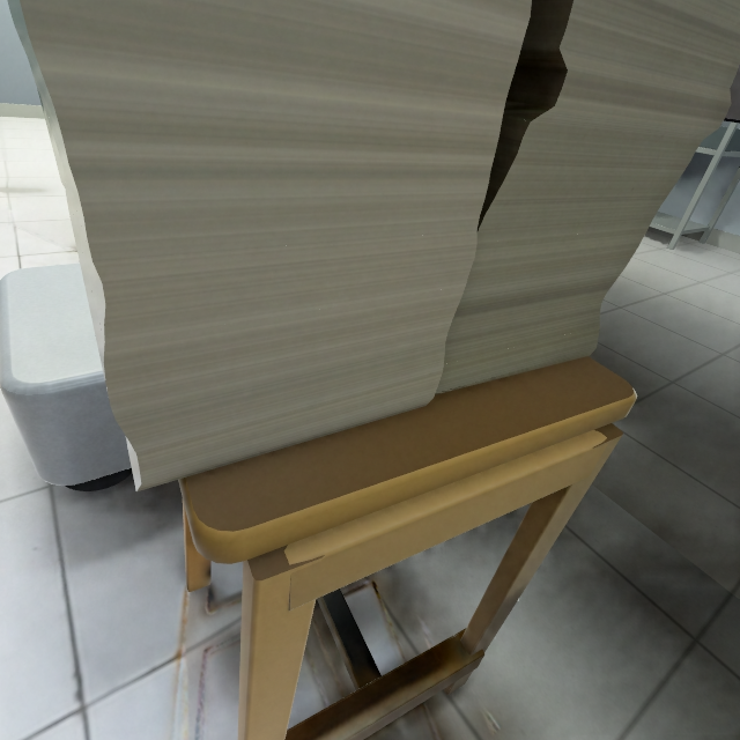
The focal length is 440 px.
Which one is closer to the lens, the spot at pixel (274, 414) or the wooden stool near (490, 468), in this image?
the spot at pixel (274, 414)
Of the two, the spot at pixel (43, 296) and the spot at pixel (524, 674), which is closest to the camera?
the spot at pixel (524, 674)
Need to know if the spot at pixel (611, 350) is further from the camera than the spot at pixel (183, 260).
yes
